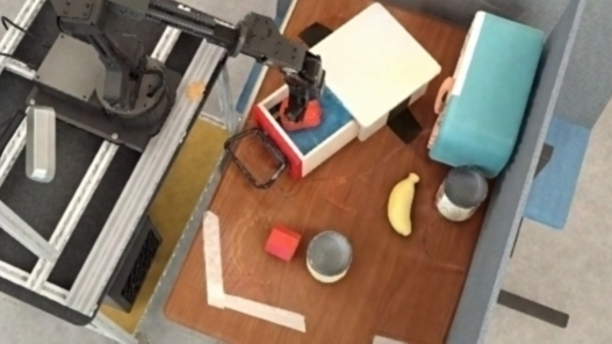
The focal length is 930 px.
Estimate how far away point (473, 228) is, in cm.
142.2
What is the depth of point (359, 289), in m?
1.377
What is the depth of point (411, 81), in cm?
139.9
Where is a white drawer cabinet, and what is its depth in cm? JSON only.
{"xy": [371, 80], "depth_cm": 139.6}
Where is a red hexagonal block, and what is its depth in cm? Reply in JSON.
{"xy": [287, 239], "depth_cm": 136.3}
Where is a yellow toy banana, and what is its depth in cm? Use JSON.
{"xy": [402, 213], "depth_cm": 139.7}
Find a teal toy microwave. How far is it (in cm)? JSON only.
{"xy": [481, 127], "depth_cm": 132.7}
